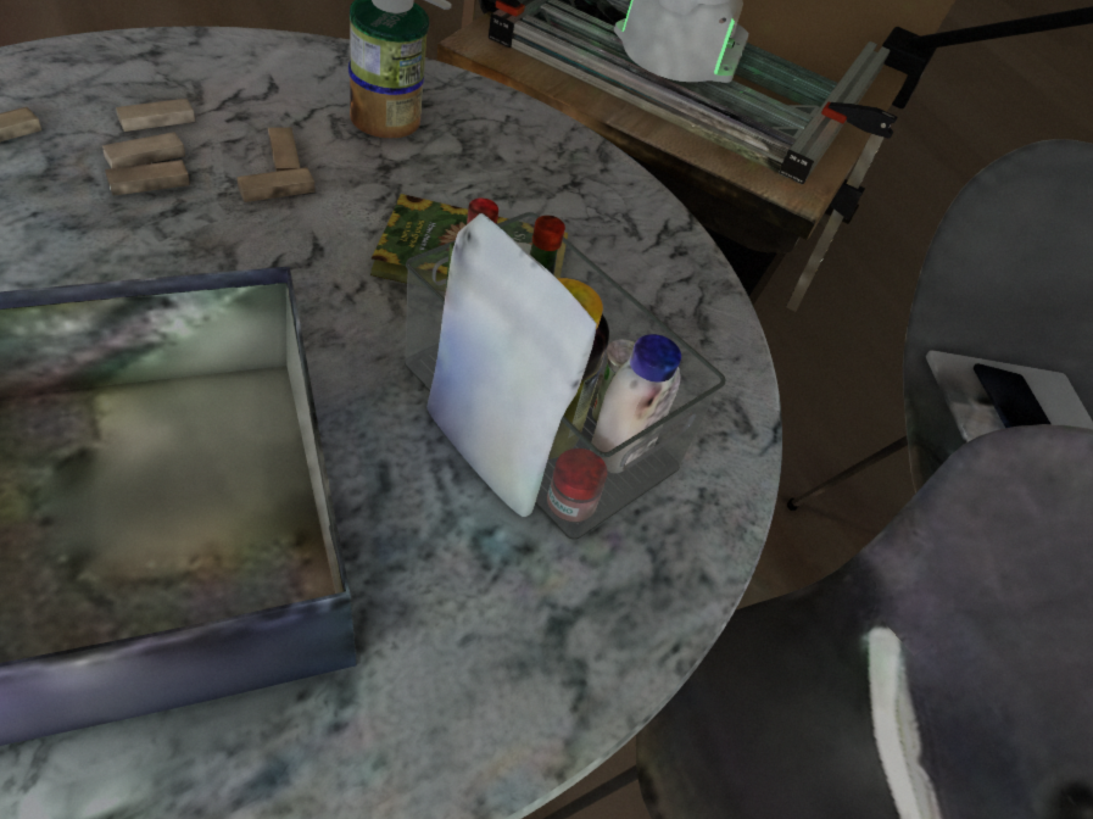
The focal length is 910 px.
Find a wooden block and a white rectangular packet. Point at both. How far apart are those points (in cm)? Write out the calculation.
Wooden block: at (261, 190), depth ~ 95.8 cm
White rectangular packet: at (490, 357), depth ~ 70.9 cm
Gap across the image ~ 33.1 cm
Depth gap = 95.8 - 70.9 = 24.9 cm
Straight-line distance = sqrt(gap across the image**2 + depth gap**2) = sqrt(33.1**2 + 24.9**2) = 41.4 cm
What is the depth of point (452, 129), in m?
1.12
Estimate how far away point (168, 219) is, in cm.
92.1
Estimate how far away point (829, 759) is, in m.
1.01
